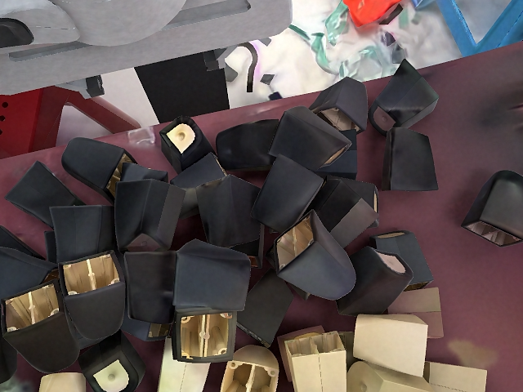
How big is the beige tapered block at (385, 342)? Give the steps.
Actual size ≈ 7.2 cm
Edges: (353, 339), (426, 346)
Size in pixels = √((426 − 353)² + (346 − 339)²) = 73 px
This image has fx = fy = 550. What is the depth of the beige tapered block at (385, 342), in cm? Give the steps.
Depth = focal length × actual size / size in pixels = 550 × 7.2 / 73 = 54.2 cm
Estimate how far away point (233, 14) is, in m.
0.331
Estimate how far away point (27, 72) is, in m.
0.335
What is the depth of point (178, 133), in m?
0.650
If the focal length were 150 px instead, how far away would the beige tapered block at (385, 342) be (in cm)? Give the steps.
Depth = focal length × actual size / size in pixels = 150 × 7.2 / 73 = 14.8 cm
